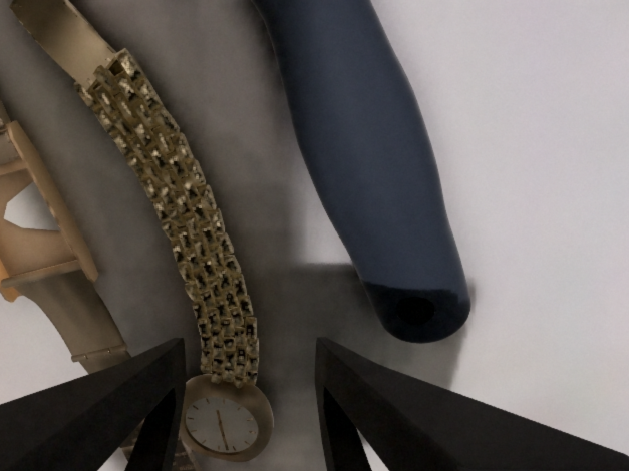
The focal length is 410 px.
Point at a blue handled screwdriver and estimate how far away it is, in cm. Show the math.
Position in the image: (351, 119)
Opposite edges: (312, 181), (430, 142)
Size in pixels = sqrt((430 - 312)**2 + (181 - 142)**2) = 124 px
True size ~ 2.4 cm
Distance = focal length * true size / size in pixels = 410 * 2.4 / 124 = 7.9 cm
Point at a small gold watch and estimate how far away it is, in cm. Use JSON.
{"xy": [134, 121], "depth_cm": 9.0}
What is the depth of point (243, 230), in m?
0.11
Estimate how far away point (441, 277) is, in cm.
9.0
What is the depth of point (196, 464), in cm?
15.5
